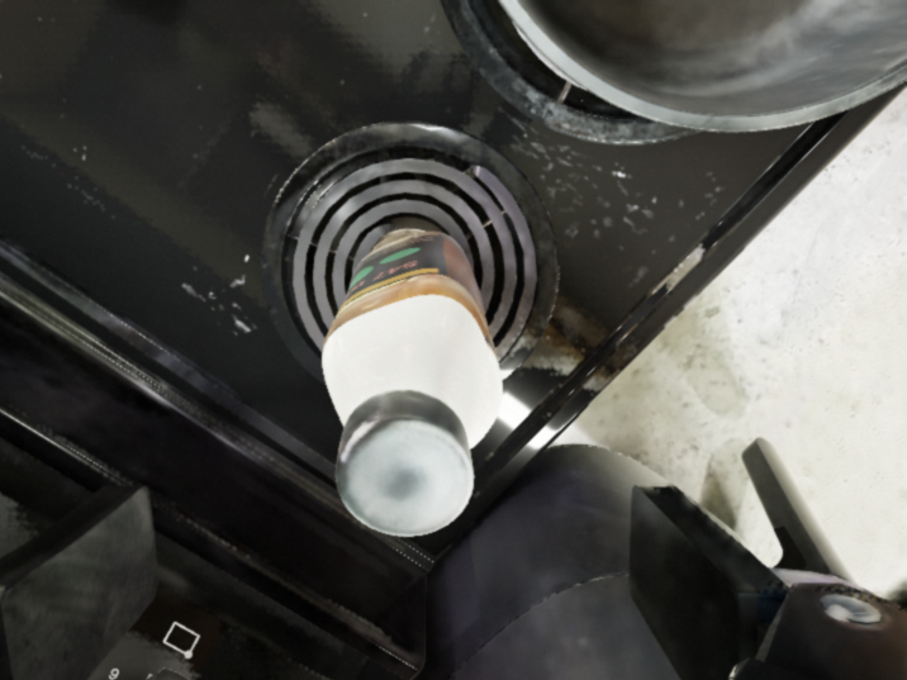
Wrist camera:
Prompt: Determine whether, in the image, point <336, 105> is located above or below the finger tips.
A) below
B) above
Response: B)

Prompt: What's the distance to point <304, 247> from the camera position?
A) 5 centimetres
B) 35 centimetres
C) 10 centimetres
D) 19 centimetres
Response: B)

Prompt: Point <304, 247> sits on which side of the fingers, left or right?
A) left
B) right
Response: A)

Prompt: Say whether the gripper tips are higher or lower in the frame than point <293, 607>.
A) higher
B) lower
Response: A)

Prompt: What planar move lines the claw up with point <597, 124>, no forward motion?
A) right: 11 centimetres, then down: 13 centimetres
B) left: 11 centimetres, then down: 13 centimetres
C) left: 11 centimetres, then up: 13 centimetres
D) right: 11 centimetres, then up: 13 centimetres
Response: D)

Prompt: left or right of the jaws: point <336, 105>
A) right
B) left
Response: B)

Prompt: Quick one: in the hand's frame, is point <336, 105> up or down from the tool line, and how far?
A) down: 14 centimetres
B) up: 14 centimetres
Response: B)

